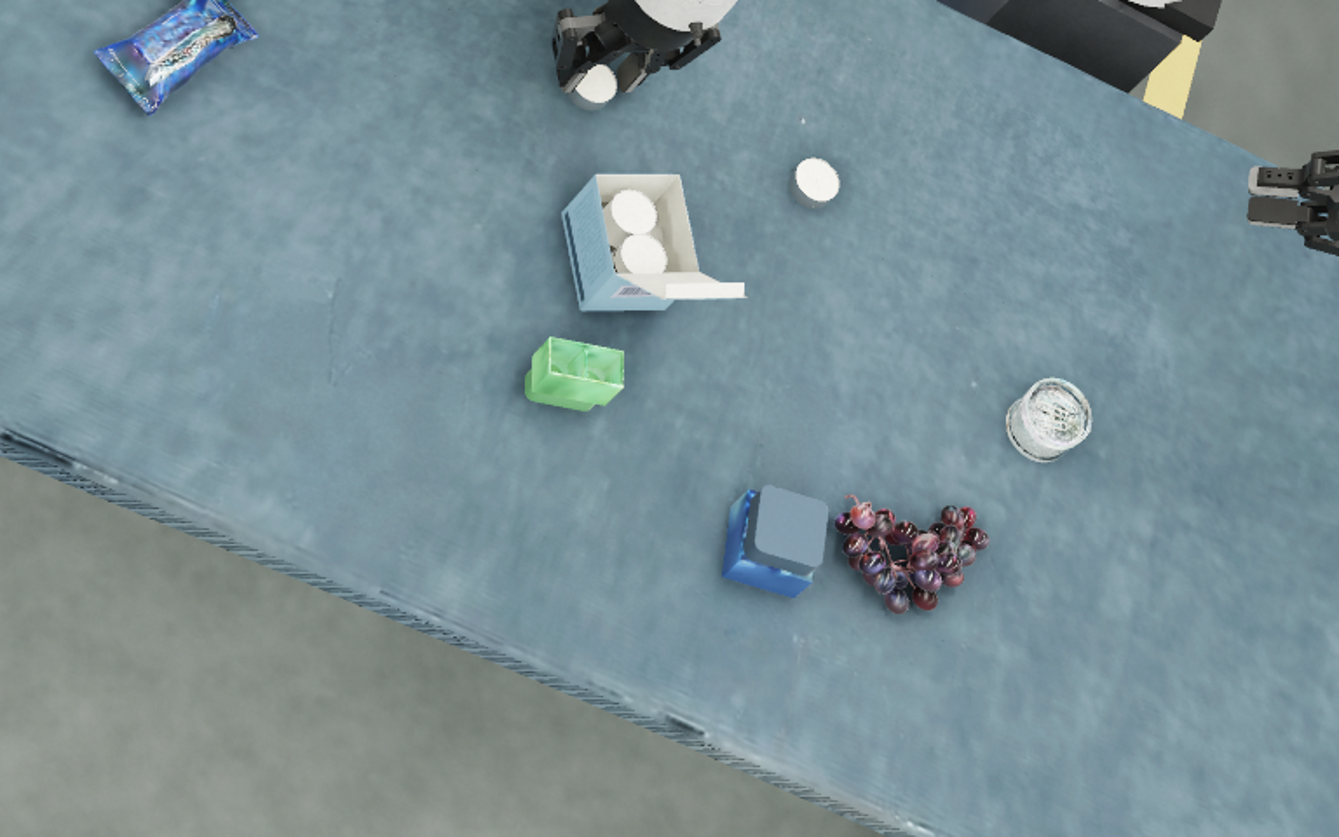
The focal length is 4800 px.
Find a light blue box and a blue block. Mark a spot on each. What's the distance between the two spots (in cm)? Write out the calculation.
Light blue box: pixel (586, 258), depth ≈ 371.4 cm
Blue block: pixel (769, 520), depth ≈ 365.5 cm
Gap in the image plane ≈ 24.5 cm
Depth gap = 371.4 - 365.5 = 5.9 cm
Total distance = sqrt(gap in the image plane^2 + depth gap^2) = sqrt(24.5^2 + 5.9^2) = 25.2 cm
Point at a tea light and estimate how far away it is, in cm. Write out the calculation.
Position in the image: (626, 213)
Opposite edges: (612, 233), (648, 198)
Apparent span = sqrt((648 - 612)^2 + (233 - 198)^2) = 50 px
Actual span ≈ 4.1 cm
Distance = focal length * actual span / apparent span = 4800 * 4.1 / 50 = 393.6 cm
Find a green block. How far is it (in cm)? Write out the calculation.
Position in the image: (565, 381)
Opposite edges: (532, 367), (622, 384)
Apparent span = sqrt((622 - 532)^2 + (384 - 367)^2) = 92 px
Actual span ≈ 7.0 cm
Distance = focal length * actual span / apparent span = 4800 * 7.0 / 92 = 365.2 cm
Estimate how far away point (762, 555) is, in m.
3.65
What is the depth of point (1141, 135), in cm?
401.5
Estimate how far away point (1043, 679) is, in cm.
376.5
